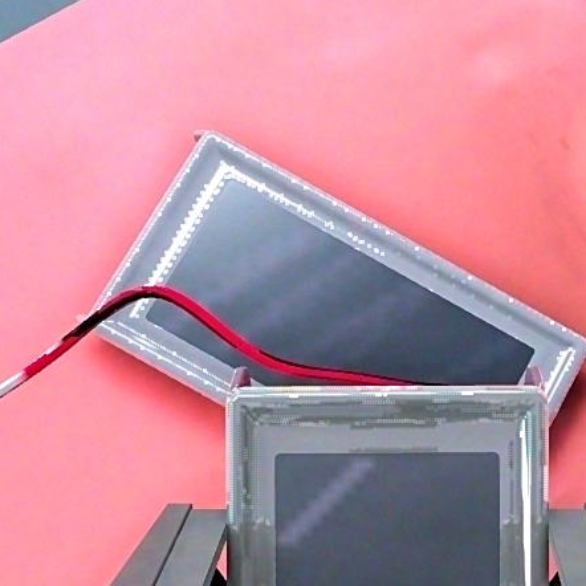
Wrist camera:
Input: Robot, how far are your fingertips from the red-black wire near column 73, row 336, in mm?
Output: 74
